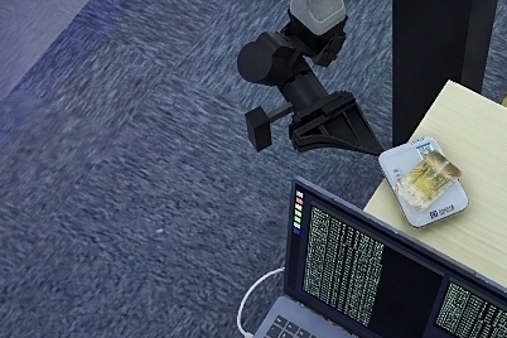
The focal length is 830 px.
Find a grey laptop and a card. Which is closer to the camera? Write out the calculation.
Grey laptop: at (414, 322), depth ≈ 95.8 cm
Card: at (419, 179), depth ≈ 113.0 cm
Compare the depths: 95.8 < 113.0
Answer: grey laptop
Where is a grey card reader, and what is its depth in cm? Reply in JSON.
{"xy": [442, 206], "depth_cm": 111.3}
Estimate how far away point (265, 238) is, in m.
1.913
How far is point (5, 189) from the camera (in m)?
2.013
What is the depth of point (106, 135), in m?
2.070
